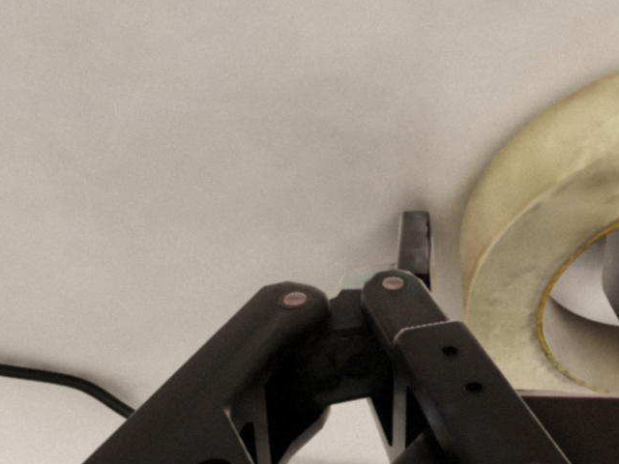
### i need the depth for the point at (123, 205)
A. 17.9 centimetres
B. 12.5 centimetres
A. 17.9 centimetres

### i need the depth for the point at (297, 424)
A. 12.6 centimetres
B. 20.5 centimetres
A. 12.6 centimetres

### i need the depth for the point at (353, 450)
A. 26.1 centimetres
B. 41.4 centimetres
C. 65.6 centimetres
A. 26.1 centimetres

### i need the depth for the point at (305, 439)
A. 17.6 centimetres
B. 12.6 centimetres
B. 12.6 centimetres

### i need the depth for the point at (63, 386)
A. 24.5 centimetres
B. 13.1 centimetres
A. 24.5 centimetres

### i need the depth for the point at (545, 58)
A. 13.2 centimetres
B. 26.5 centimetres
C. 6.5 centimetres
A. 13.2 centimetres

